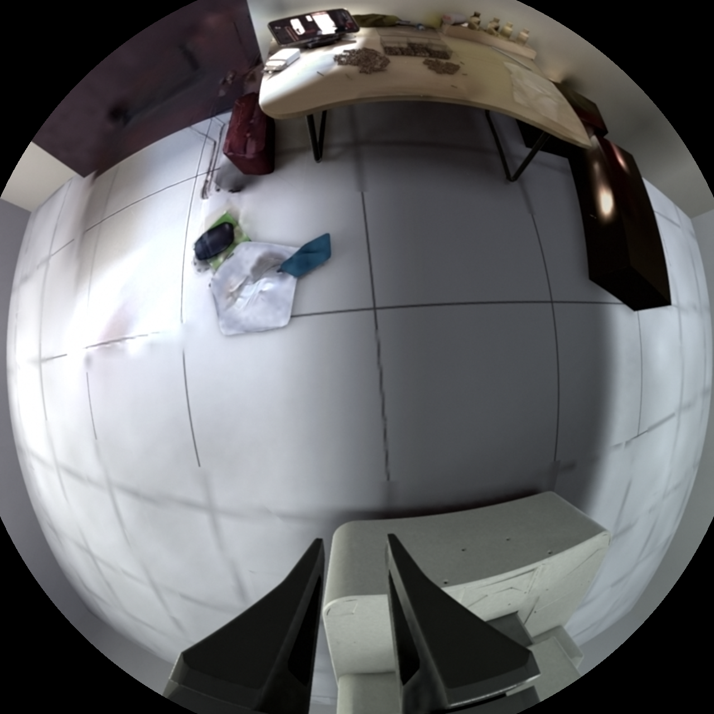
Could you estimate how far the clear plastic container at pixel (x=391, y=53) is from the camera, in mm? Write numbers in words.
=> Two hundred forty millimetres
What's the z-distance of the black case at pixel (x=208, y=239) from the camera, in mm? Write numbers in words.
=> Four hundred fifty millimetres
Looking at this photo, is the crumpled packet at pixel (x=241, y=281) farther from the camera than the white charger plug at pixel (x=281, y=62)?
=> Yep
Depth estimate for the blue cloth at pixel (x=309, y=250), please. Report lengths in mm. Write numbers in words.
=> Four hundred sixty-five millimetres
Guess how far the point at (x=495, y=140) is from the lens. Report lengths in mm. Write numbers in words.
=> Four hundred seventy-two millimetres
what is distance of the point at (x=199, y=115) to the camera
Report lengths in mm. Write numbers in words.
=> Four hundred fifty-eight millimetres
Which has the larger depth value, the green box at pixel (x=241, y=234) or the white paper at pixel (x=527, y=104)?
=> The green box
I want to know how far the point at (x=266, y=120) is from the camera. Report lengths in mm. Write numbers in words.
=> Three hundred eighty-seven millimetres
